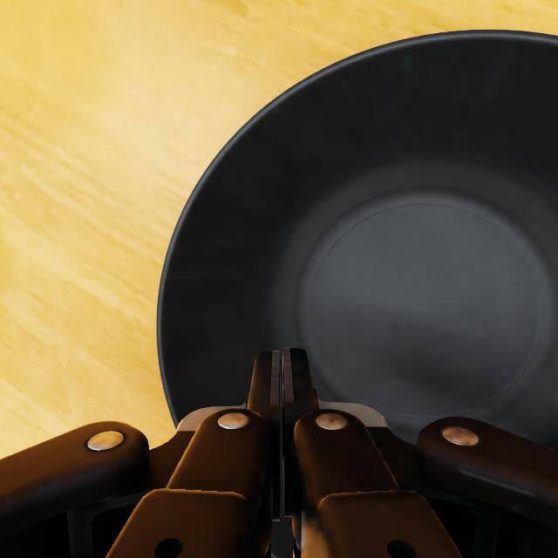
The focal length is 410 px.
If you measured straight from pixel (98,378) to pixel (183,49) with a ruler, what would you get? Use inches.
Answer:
6.7 in
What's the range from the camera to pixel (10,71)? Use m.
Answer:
0.209 m
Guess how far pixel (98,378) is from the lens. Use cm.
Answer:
22.2 cm
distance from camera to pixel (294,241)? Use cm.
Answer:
17.4 cm
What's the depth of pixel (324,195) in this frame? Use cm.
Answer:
16.6 cm
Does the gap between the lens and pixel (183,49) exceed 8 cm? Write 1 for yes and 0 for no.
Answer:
1
